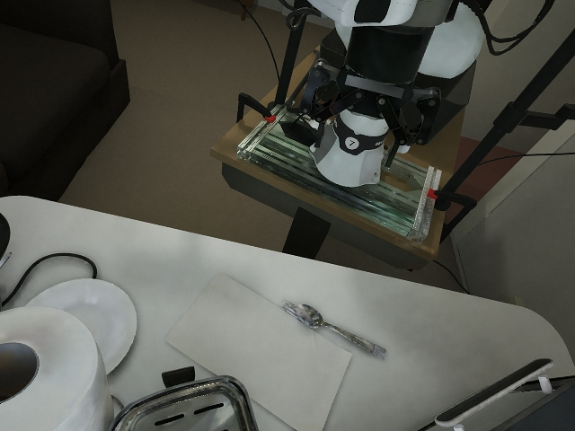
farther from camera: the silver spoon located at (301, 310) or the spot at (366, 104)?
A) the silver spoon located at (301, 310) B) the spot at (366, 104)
A

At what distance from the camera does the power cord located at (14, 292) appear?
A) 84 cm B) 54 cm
B

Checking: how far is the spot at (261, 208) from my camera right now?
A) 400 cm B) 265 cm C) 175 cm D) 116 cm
C

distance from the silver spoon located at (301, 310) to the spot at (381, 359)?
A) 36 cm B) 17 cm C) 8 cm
B

